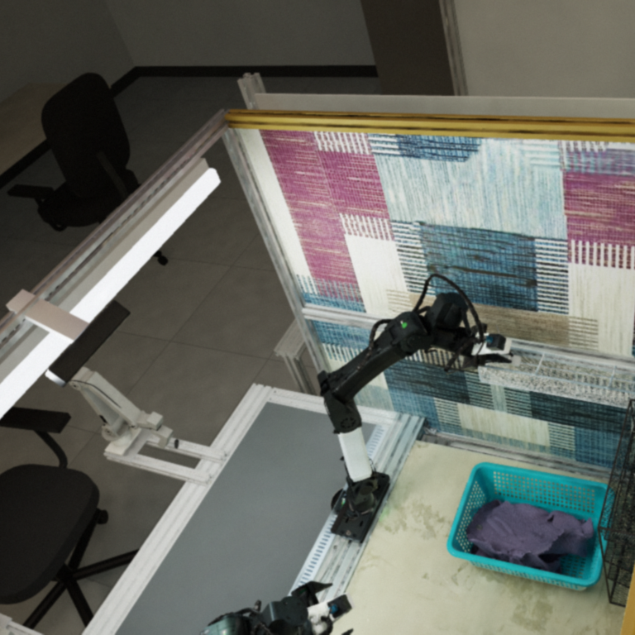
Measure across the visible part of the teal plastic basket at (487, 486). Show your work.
Physical size ≈ 24.9 cm
Edges: (520, 576), (544, 472)
Size in the image = √((544 - 520)² + (576 - 472)²) = 107 px
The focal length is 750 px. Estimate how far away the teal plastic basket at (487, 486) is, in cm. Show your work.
Distance = focal length × physical size / size in the image = 750 × 24.9 / 107 = 174.5 cm
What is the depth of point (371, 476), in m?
1.838
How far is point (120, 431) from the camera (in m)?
2.178
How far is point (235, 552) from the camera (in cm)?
194.5
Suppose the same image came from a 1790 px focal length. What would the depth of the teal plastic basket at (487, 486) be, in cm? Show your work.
Distance = focal length × physical size / size in the image = 1790 × 24.9 / 107 = 416.6 cm
